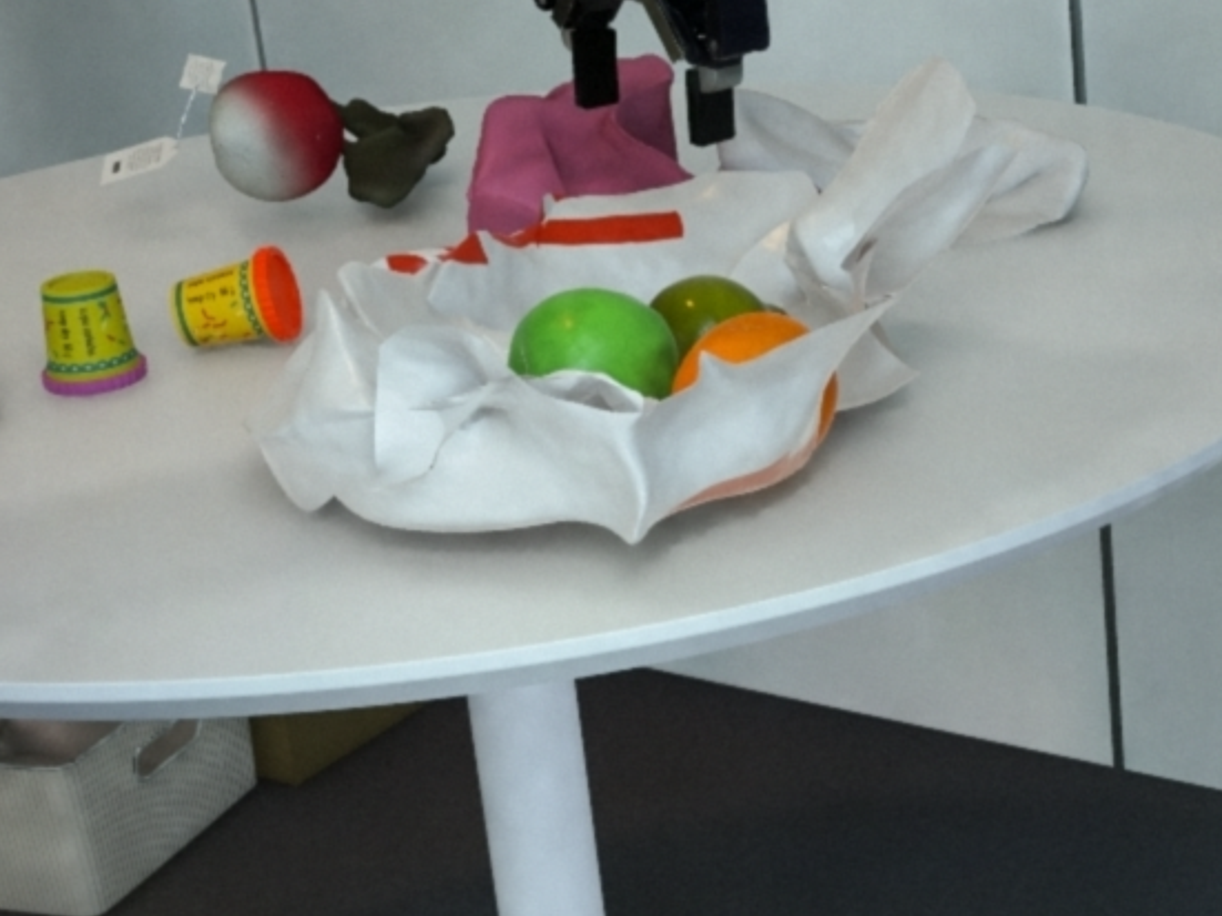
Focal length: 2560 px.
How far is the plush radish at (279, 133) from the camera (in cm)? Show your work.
True size ≈ 7.9 cm
Opposite edges: (273, 201), (285, 71)
Size in pixels = √((285 - 273)² + (201 - 71)²) = 131 px
Distance from the camera = focal length × true size / size in pixels = 2560 × 7.9 / 131 = 154.4 cm
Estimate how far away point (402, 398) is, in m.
1.039
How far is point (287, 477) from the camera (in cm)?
111.2
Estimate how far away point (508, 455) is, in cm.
103.9
